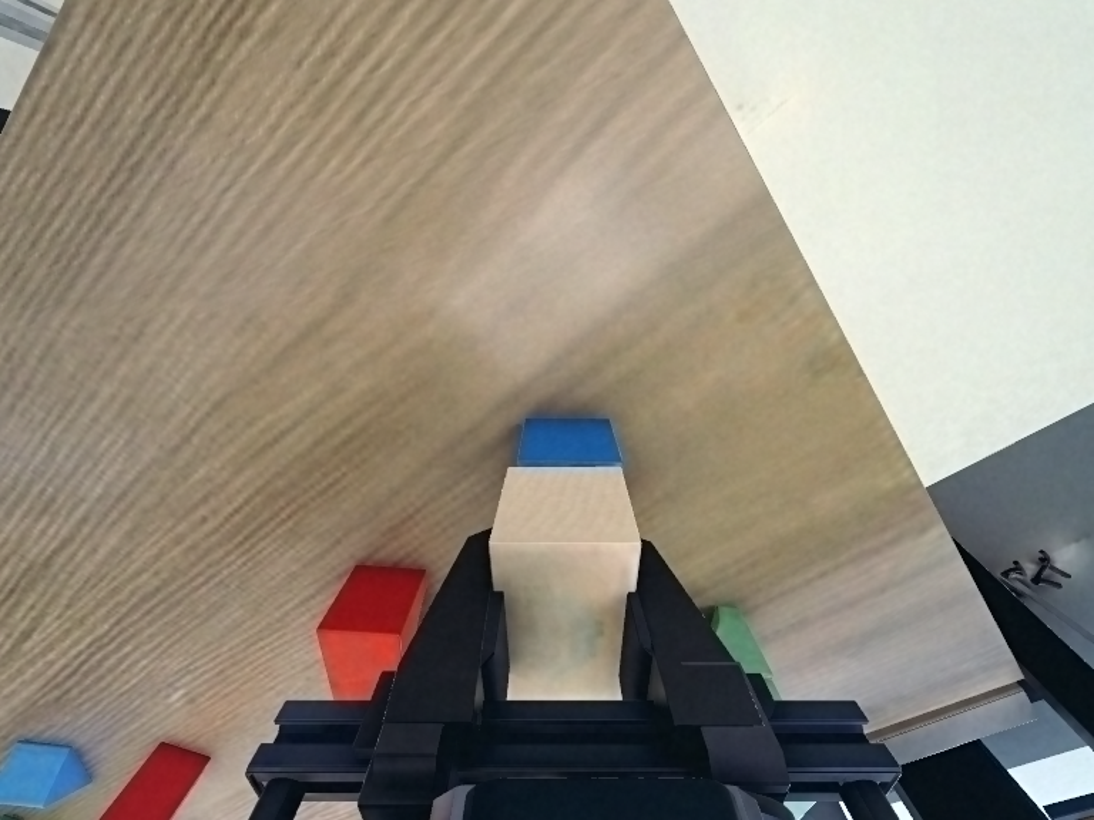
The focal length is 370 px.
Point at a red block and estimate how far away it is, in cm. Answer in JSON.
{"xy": [158, 796], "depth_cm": 19.8}
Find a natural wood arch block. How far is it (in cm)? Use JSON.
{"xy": [554, 627], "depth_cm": 8.2}
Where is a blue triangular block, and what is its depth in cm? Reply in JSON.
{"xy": [20, 780], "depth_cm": 20.9}
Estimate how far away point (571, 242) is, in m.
0.11
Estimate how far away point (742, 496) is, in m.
0.14
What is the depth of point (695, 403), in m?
0.13
